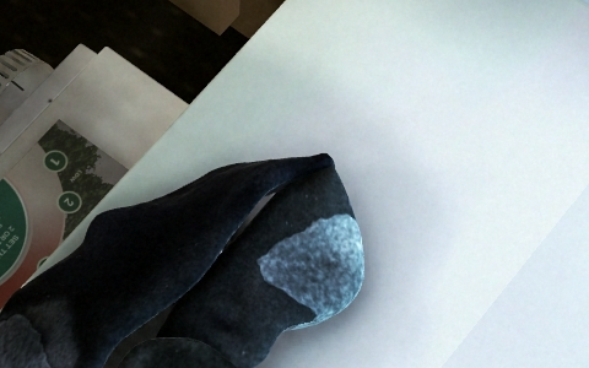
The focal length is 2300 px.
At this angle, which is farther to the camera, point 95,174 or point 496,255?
point 95,174

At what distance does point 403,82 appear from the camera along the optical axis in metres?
1.023

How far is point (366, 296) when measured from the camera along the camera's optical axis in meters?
0.976

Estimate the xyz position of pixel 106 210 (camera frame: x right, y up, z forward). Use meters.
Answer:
(-0.081, -0.011, 0.988)

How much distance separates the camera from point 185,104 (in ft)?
3.940

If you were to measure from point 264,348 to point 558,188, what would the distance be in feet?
0.534

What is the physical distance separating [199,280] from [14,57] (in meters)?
0.336

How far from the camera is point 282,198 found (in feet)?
3.114

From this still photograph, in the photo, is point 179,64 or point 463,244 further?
point 179,64

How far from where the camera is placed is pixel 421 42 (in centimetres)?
103.2

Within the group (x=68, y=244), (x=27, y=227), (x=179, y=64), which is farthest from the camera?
(x=179, y=64)

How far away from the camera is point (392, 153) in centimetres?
100.7

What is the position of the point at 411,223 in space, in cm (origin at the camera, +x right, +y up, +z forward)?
(5.1, -1.7, 99.2)

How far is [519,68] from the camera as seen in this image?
102.9 centimetres

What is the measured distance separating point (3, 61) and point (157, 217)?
295 mm

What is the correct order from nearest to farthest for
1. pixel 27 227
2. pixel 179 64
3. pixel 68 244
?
pixel 68 244 → pixel 27 227 → pixel 179 64

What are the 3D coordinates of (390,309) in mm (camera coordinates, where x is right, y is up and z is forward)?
(41, -53, 974)

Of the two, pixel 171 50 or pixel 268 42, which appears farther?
pixel 171 50

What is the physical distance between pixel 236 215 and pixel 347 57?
12.6cm

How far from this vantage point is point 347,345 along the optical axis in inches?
38.03

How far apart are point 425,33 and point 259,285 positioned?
16.7 cm

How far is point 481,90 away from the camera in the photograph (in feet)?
3.356

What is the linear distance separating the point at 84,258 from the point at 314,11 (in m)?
0.167
